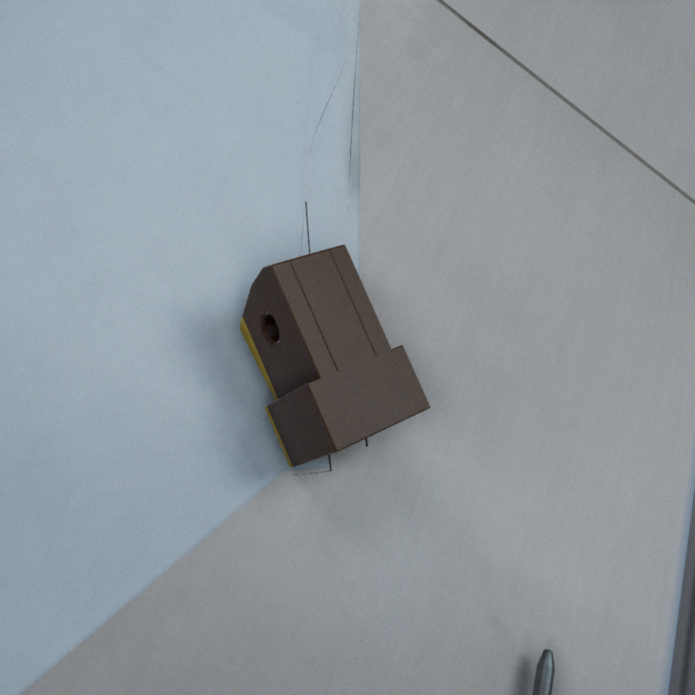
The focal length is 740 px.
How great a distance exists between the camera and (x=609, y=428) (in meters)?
0.265

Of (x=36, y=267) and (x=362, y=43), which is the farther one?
(x=362, y=43)

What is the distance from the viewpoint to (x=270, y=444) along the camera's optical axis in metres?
0.204

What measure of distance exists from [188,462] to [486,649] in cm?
10.1

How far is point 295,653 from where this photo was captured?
18.7 cm

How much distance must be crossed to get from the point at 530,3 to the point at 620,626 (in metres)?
0.267

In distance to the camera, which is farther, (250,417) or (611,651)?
(611,651)

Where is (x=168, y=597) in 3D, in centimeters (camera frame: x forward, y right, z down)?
(17.8, -4.3, 6.0)

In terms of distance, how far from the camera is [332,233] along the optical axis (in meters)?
0.239

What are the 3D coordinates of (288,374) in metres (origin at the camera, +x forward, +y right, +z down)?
(0.196, -0.016, 0.007)

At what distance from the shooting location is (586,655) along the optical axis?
226 millimetres

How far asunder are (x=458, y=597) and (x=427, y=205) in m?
0.133

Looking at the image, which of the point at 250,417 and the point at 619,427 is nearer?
the point at 250,417

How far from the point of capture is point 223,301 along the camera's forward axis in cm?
21.3

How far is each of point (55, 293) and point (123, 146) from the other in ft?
0.171

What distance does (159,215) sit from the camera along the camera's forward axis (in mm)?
213

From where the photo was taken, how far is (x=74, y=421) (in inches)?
7.18
